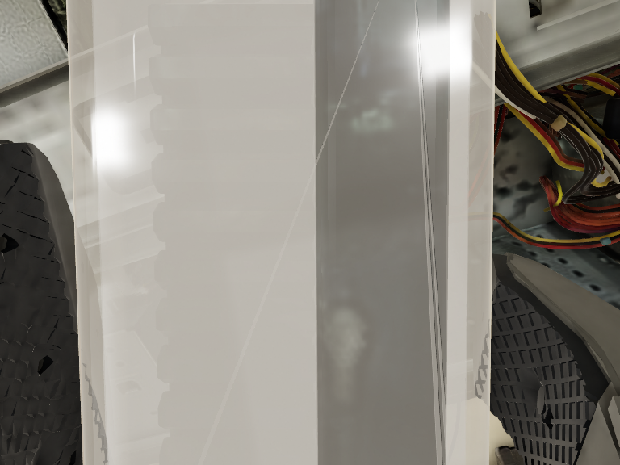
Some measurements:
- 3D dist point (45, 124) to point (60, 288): 14.5cm.
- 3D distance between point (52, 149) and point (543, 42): 21.0cm.
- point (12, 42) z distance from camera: 17.1cm.
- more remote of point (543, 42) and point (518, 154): Point (518, 154).
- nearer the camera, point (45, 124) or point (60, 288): Point (60, 288).
